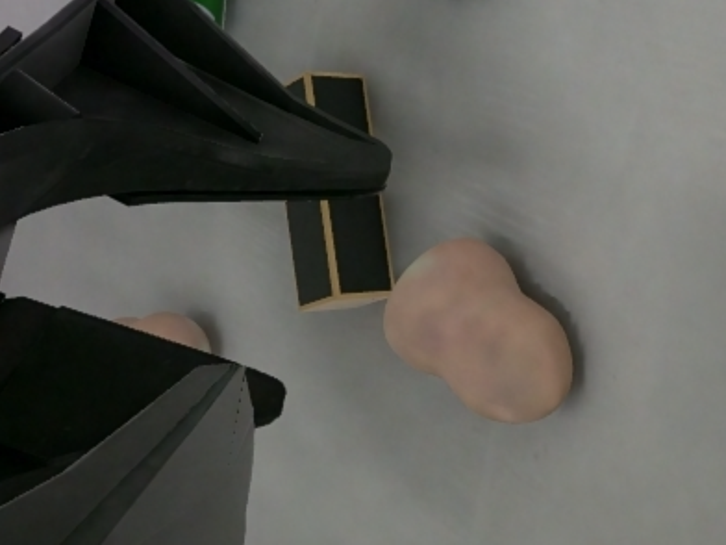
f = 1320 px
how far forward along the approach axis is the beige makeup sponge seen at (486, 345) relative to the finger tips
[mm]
116 mm
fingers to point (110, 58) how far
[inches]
7.0 in
